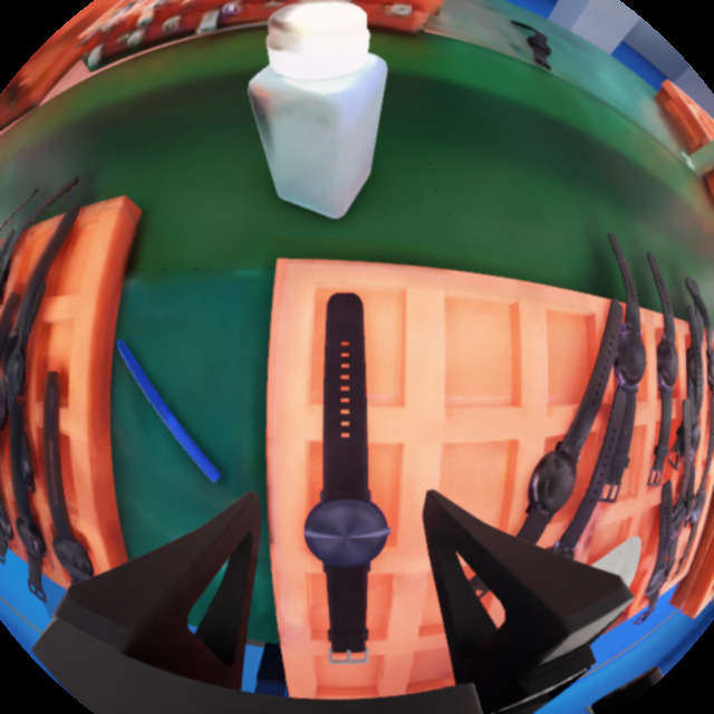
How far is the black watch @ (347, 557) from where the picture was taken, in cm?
~13.9 centimeters

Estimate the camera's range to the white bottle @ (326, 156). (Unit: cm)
~13.0 centimeters

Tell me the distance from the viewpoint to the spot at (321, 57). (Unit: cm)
~7.7 centimeters

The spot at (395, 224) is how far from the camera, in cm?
~19.7 centimeters

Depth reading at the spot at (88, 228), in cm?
~16.7 centimeters

